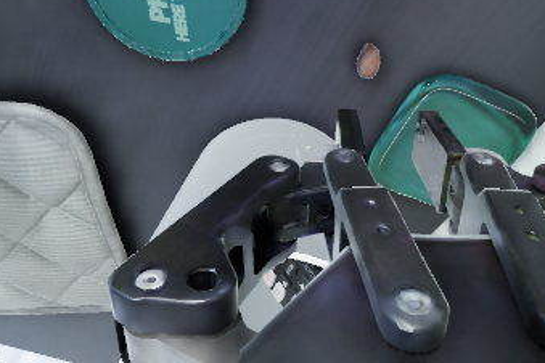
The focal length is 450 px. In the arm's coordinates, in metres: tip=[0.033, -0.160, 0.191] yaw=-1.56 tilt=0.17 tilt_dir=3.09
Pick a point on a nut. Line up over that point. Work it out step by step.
Nut: at (368, 58)
Spot straight below the gripper: (362, 35)
Error right in the image: about 0.005 m
Error up in the image: about -0.010 m
Image right, in the arm's axes = (cos(yaw), sin(yaw)) = (cos(-1.56), sin(-1.56)) = (0.011, -1.000)
Image up, in the arm's axes = (-sin(yaw), cos(yaw)) = (1.000, 0.011)
Move = error right * image right + error up * image up = 0.005 * (0.011, -1.000) + (-0.010) * (1.000, 0.011) = (-0.010, -0.005) m
Goal = tip + move = (0.033, -0.160) + (-0.010, -0.005) = (0.023, -0.165) m
Length of the move = sqrt((-0.010)^2 + (-0.005)^2) = 0.011 m
Lined up before the move (within 0.02 m)? 0.011 < 0.02, so yes
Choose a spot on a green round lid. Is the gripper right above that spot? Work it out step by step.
Green round lid: at (163, 7)
Spot straight below the gripper: (362, 35)
Error right in the image: about -0.108 m
Error up in the image: about 0.016 m
Image right, in the arm's axes = (cos(yaw), sin(yaw)) = (cos(-1.56), sin(-1.56)) = (0.011, -1.000)
Image up, in the arm's axes = (-sin(yaw), cos(yaw)) = (1.000, 0.011)
Move = error right * image right + error up * image up = -0.108 * (0.011, -1.000) + 0.016 * (1.000, 0.011) = (0.015, 0.108) m
Goal = tip + move = (0.033, -0.160) + (0.015, 0.108) = (0.048, -0.052) m
Length of the move = sqrt(0.015^2 + 0.108^2) = 0.109 m
Lined up (within 0.02 m)? 0.109 >= 0.02, so no
